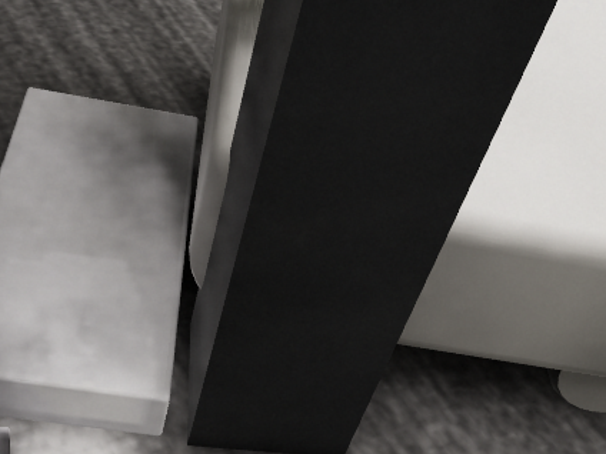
the depth at point <316, 361>? (in centimetres) Answer in a sentence. Answer: The distance from the camera to point <316, 361> is 73.3 centimeters.
What's the distance to the light grey box at <102, 280> from the camera position? (in centimetres) Answer in a sentence. Answer: The light grey box at <102, 280> is at a depth of 84.6 centimeters.
how far point <596, 249> from the light grey box at <102, 280>
(in centimetres) Answer in a sentence. Answer: From point <596, 249> to the light grey box at <102, 280> it is 43.2 centimeters.
Depth estimate for point <502, 3>, please. (in centimetres) Answer in a sentence. Answer: Along the camera's viewing axis, point <502, 3> is 52.9 centimeters out.
Which has the lower depth value, point <150, 291> or point <448, 196>? Answer in a sentence. Answer: Between point <150, 291> and point <448, 196>, the one that comes first in depth is point <448, 196>.
point <312, 244> further than 90 centimeters from cam
Write 1 for yes and 0 for no. Answer: 0
